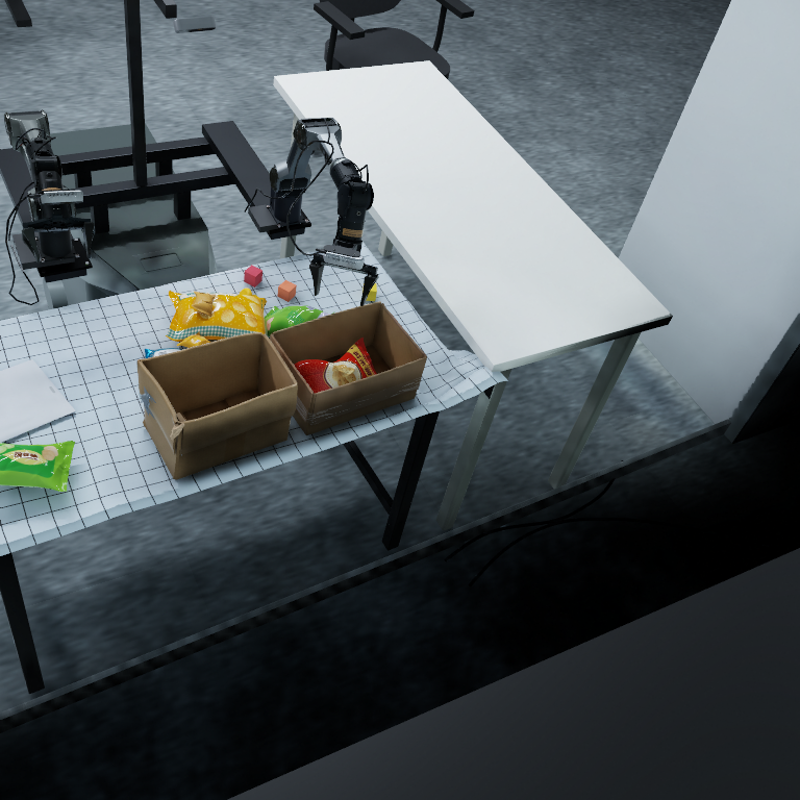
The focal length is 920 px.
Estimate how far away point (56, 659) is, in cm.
242.5
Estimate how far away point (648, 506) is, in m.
3.13
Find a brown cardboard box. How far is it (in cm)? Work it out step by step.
Pixel: (252, 403)
Endpoints: (142, 423), (297, 385)
Apparent span = √((297 − 142)² + (423 − 385)²) = 160 px
Actual span ≈ 36.1 cm
Depth = focal length × actual span ÷ apparent span = 920 × 36.1 ÷ 160 = 207.6 cm
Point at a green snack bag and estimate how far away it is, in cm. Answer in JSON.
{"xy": [48, 465], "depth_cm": 186.4}
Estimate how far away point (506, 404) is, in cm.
334.7
